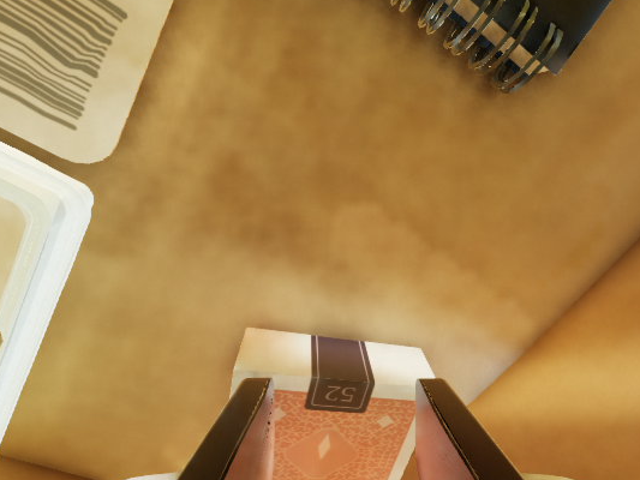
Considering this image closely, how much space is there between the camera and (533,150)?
8.9 centimetres

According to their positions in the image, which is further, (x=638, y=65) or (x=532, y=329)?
(x=532, y=329)

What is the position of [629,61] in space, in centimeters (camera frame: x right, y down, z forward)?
(9.0, -5.1, 8.1)

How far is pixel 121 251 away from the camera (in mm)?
96

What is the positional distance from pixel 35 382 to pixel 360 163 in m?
0.135

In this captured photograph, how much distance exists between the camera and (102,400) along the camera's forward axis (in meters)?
0.117

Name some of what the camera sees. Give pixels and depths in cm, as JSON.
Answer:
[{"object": "spiral notebook", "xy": [506, 12], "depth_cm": 6.6}]

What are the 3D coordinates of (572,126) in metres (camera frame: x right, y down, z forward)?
(0.077, -0.034, 0.087)

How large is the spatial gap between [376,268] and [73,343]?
0.345ft

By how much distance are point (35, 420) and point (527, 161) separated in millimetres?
195

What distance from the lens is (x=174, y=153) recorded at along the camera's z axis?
0.283 feet

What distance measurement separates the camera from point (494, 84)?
77mm

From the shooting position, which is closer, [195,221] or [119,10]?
[119,10]

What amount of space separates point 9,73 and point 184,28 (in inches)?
1.42

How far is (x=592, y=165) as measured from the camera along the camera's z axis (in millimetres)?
91

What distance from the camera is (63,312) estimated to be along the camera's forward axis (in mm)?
103

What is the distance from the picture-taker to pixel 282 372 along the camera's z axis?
90 millimetres
